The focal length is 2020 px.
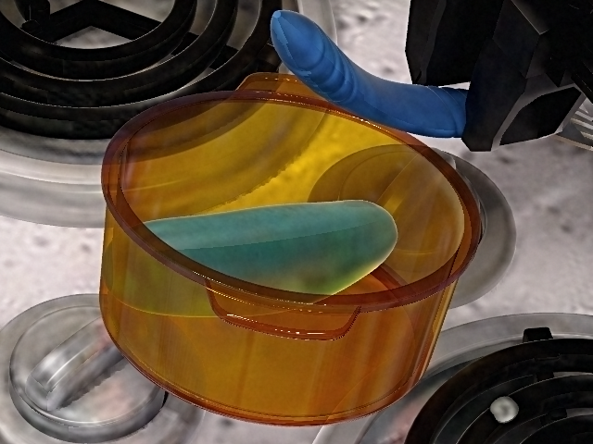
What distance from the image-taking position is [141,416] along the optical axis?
0.465 meters

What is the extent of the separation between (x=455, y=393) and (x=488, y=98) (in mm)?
72

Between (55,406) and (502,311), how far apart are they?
118 millimetres

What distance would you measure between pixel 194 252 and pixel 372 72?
0.400ft

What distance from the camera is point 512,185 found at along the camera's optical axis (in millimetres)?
534

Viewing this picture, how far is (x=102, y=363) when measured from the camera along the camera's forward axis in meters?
0.466

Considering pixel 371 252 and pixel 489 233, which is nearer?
pixel 371 252

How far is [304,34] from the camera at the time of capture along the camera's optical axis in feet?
1.485

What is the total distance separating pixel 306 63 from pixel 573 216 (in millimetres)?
108

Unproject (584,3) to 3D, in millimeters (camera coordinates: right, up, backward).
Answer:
(65, 50, -457)

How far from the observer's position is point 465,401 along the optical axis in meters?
0.469

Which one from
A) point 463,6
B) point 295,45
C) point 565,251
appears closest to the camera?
point 295,45

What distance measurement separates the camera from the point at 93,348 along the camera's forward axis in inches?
18.17

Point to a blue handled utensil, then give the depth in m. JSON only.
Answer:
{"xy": [392, 106], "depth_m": 0.481}

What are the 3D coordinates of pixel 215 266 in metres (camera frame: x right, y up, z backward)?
(-0.018, -0.010, -0.456)

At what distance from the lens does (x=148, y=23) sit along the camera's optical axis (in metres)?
0.545

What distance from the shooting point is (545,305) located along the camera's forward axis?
508 mm

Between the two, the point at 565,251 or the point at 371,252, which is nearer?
the point at 371,252
